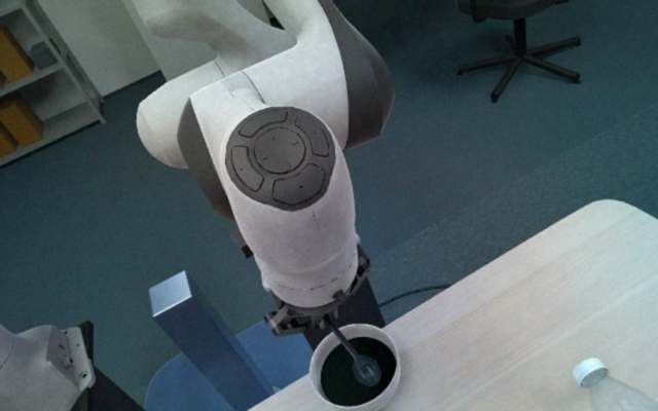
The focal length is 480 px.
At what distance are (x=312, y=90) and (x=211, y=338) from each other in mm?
692

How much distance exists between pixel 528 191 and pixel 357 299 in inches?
47.57

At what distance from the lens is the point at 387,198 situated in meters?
2.012

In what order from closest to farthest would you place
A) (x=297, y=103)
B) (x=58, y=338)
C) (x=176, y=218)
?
(x=297, y=103)
(x=58, y=338)
(x=176, y=218)

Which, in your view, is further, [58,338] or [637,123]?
[637,123]

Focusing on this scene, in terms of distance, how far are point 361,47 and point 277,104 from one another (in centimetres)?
8.1

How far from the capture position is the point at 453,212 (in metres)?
1.840

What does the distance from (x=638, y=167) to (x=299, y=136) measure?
181.4cm

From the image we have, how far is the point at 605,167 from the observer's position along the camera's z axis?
177.7cm

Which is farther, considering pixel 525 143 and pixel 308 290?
pixel 525 143

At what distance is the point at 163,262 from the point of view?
7.028ft

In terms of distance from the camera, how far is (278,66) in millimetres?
377

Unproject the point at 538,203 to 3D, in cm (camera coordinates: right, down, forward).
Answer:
(75.3, -0.6, 174.5)

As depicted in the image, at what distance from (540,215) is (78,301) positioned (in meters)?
1.921

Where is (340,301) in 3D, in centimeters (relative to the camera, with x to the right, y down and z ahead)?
(1.0, 8.2, 41.4)

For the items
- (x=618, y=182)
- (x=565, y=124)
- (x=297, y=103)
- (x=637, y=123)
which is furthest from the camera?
(x=565, y=124)

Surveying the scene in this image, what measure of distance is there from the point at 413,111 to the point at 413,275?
1066mm

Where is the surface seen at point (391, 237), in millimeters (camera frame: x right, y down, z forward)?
(236, 123, 1839)

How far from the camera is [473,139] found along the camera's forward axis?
2135mm

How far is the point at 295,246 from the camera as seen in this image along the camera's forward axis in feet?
1.050

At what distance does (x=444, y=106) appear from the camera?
7.868 ft

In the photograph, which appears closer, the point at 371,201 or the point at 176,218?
the point at 371,201

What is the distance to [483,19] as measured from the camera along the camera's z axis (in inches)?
83.44
